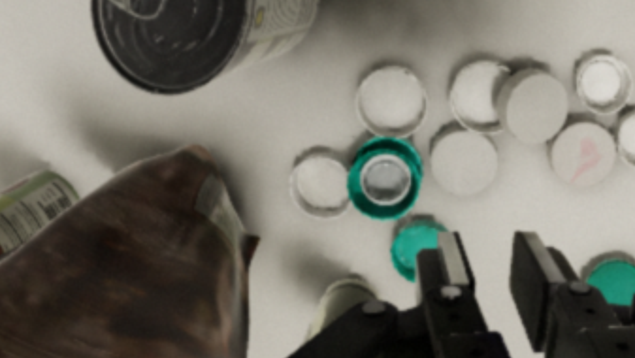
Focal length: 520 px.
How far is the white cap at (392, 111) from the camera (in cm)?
29.6
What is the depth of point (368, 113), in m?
0.297
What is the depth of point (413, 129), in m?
0.288
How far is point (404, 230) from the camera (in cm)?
31.2
